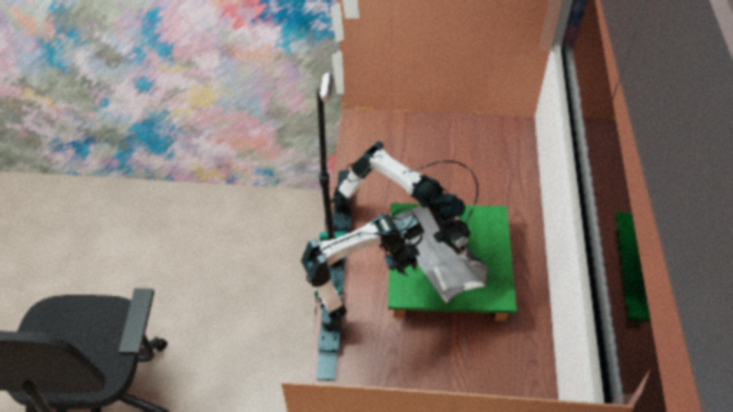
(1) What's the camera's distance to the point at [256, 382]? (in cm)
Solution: From the viewpoint of this photo, the point at [256, 382] is 333 centimeters away.
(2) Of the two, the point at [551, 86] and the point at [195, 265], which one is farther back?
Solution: Comparing the point at [195, 265] and the point at [551, 86], the more distant object is the point at [195, 265].
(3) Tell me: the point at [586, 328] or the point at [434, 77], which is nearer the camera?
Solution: The nearer to the camera, of the point at [586, 328] and the point at [434, 77], is the point at [586, 328].
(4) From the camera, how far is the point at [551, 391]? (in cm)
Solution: The point at [551, 391] has a depth from the camera of 251 centimeters.
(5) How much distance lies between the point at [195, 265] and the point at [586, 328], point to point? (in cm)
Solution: The distance separating the point at [195, 265] and the point at [586, 328] is roughly 208 centimeters.
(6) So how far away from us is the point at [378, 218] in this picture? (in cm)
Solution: The point at [378, 218] lies at roughly 233 centimeters from the camera.
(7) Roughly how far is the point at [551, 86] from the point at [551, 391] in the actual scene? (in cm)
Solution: The Euclidean distance from the point at [551, 86] to the point at [551, 391] measures 115 centimeters.
